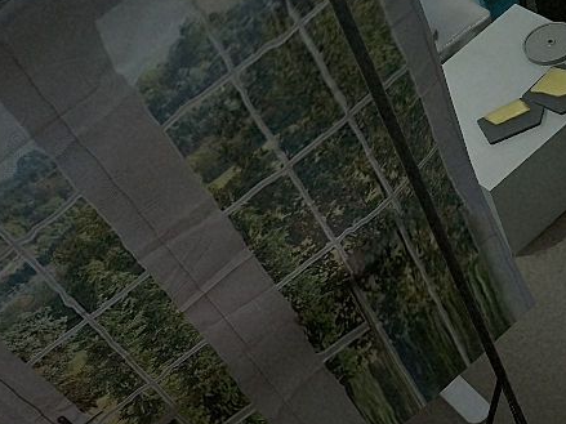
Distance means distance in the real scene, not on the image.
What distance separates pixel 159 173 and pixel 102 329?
284 mm

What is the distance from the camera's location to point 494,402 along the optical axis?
2180 mm

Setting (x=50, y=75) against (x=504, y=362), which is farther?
(x=504, y=362)

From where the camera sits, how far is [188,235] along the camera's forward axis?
1.577 metres

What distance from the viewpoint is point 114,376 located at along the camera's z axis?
1657 mm

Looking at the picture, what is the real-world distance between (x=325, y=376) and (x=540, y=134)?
103.2 centimetres

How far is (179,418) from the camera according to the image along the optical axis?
5.827 ft

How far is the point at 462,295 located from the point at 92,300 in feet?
2.403

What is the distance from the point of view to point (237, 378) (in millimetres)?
1795

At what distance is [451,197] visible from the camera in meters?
1.871

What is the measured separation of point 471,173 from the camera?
73.87 inches

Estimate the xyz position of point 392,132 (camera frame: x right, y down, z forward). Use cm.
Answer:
(17.3, -12.6, 154.6)

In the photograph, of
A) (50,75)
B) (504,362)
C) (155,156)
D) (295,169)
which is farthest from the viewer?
(504,362)

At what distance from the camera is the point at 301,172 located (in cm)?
162.0

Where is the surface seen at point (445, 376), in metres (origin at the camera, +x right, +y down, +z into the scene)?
(0.353, 0.359, 2.114)

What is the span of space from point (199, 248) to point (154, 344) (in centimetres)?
19.3

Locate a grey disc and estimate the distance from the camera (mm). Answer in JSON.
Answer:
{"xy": [539, 40], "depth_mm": 2751}

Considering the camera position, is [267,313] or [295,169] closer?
[295,169]
